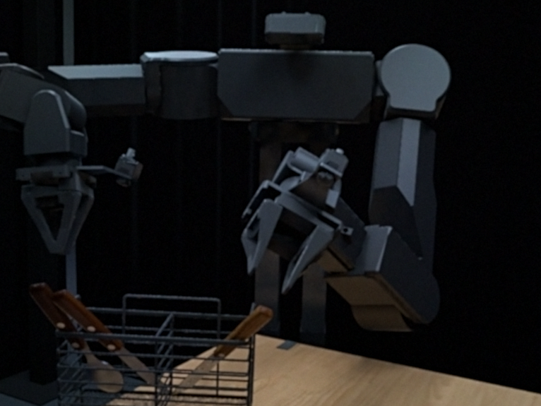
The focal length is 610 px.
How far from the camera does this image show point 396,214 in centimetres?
96.0

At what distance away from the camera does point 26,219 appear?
7.779 ft

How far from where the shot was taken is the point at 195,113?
105.2 cm

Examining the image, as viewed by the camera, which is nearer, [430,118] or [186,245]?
[430,118]

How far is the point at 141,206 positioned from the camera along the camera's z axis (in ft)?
7.490

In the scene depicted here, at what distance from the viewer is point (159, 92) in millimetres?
1040

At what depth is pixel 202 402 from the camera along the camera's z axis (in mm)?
630

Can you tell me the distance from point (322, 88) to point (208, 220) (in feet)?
4.031

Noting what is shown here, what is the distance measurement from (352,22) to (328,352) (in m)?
1.200

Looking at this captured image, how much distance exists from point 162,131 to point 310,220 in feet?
5.449

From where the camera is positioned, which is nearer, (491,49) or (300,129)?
(300,129)

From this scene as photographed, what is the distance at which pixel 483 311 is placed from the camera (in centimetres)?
178.3

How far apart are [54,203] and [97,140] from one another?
5.618 ft

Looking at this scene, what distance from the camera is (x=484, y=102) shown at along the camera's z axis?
172.5 cm

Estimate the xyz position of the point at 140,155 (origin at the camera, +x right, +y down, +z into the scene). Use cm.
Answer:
(-48.6, -17.7, 226.8)

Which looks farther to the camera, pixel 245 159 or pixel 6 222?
pixel 6 222

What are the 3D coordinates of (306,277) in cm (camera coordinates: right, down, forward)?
(7.0, 14.6, 118.6)
